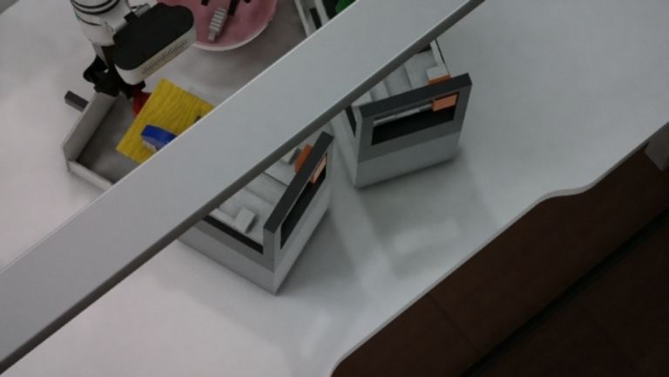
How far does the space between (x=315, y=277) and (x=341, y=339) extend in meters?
0.078

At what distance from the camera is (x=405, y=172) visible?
284.3cm

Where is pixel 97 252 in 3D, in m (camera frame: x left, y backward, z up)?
(0.149, -1.542, -0.040)

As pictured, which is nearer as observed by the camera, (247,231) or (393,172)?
(247,231)

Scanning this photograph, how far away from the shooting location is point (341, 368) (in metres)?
3.536

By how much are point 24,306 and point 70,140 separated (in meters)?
1.243

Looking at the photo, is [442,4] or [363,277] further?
[363,277]

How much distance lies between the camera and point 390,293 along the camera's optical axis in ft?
9.205

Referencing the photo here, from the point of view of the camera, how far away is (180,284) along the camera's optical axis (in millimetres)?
2802

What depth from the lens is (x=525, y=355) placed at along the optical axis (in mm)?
3549

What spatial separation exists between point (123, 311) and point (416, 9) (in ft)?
4.126

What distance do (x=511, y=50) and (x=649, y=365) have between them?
81.3 centimetres

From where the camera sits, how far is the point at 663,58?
114.14 inches

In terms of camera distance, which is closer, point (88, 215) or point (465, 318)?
point (88, 215)

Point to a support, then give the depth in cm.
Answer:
(219, 14), 287.2 cm

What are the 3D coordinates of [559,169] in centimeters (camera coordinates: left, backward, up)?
(-26.3, -285.5, 2.2)

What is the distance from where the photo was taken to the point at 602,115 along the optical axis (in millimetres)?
2876

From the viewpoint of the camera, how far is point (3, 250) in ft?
9.215
